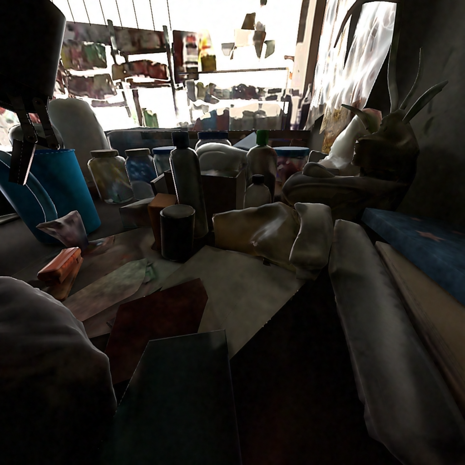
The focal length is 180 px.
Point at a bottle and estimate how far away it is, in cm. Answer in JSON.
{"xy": [189, 175], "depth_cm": 30.7}
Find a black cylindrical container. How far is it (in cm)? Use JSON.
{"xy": [170, 230], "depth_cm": 28.0}
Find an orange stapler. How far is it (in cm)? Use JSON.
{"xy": [57, 280], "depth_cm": 22.4}
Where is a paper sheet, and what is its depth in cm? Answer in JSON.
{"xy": [241, 310], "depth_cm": 19.0}
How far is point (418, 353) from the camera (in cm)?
11.4
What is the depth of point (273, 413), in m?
0.146
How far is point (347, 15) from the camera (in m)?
0.358
